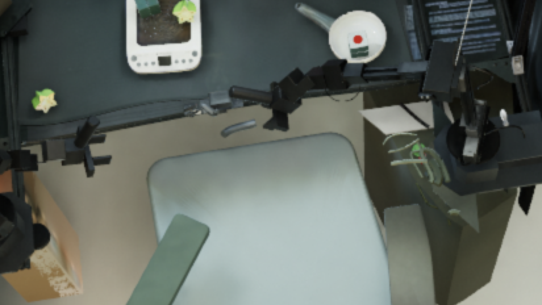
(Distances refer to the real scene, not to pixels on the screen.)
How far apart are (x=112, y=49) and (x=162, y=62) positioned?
12.4 cm

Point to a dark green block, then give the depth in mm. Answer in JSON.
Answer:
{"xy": [142, 4], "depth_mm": 2583}

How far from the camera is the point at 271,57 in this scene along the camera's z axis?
2.594 m

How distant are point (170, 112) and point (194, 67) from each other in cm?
10.4

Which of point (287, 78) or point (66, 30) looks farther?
point (66, 30)

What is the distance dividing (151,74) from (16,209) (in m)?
0.393

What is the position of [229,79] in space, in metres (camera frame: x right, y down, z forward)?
(-0.085, -0.150, 2.582)

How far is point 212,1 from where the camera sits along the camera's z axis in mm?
2654

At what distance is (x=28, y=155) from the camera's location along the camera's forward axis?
7.542 feet

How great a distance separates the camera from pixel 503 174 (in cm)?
243.1

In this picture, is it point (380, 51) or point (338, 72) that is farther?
point (380, 51)

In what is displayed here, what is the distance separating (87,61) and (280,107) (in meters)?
0.497

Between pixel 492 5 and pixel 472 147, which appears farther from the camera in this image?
pixel 492 5

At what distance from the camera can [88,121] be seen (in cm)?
230.5

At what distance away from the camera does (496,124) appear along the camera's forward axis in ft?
8.109

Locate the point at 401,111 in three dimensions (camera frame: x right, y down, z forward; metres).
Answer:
(0.276, -0.087, 2.644)

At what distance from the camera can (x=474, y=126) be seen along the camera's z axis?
7.544 feet

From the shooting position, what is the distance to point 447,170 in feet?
8.014
